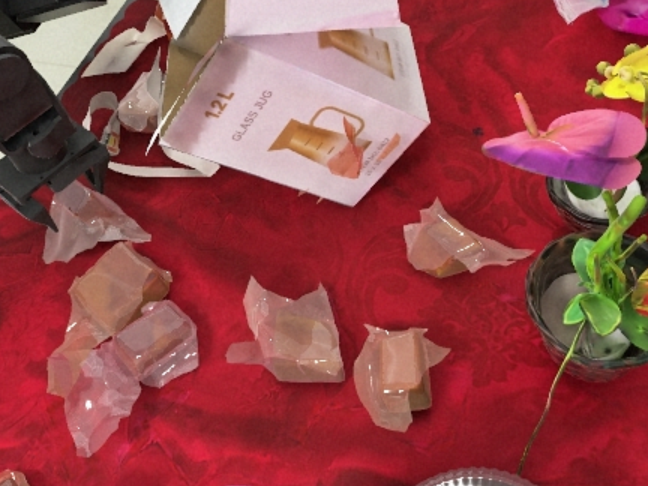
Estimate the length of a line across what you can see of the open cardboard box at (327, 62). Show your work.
Actual size ≈ 29.9 cm
Opposite edges: (168, 48), (418, 71)
Size in the image = sqrt((418 - 168)^2 + (71 - 48)^2) = 251 px
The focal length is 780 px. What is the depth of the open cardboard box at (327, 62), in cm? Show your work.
Distance = focal length * actual size / size in the image = 780 * 29.9 / 251 = 92.9 cm
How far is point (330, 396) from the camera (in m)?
0.781
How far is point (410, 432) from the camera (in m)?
0.743
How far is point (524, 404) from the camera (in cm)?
75.7
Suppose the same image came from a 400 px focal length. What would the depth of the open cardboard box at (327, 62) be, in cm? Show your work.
Distance = focal length * actual size / size in the image = 400 * 29.9 / 251 = 47.6 cm
